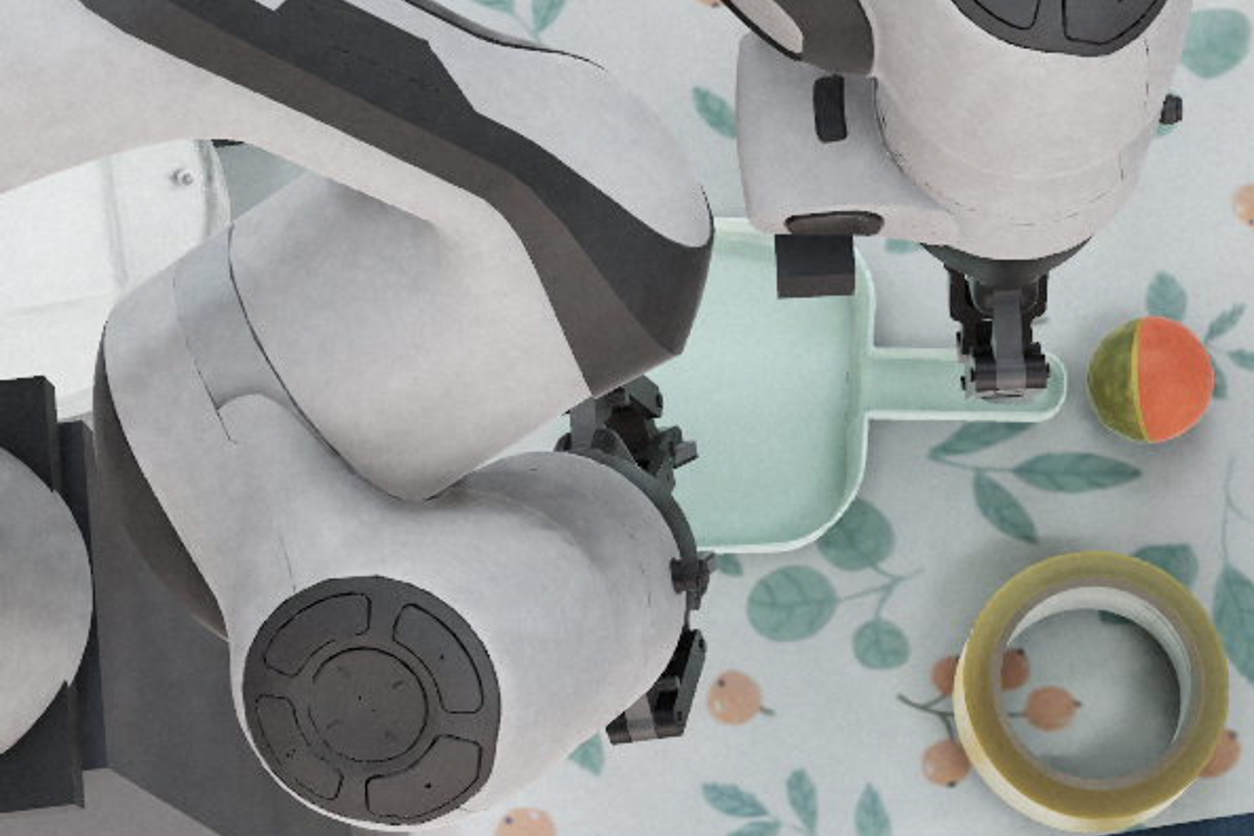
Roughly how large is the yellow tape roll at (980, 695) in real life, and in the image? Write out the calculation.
Real span ≈ 10.7 cm
Edge pixels: (992, 789), (1190, 591)
Span in pixels = √((1190 - 992)² + (789 - 591)²) = 280 px
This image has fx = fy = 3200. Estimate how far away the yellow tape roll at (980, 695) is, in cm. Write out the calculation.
Depth = focal length × real span / span in pixels = 3200 × 10.7 / 280 = 122.3 cm
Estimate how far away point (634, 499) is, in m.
0.983
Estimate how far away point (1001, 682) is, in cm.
125.4
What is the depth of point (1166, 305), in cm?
129.1
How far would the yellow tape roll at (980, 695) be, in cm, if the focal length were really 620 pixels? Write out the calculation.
Depth = focal length × real span / span in pixels = 620 × 10.7 / 280 = 23.7 cm
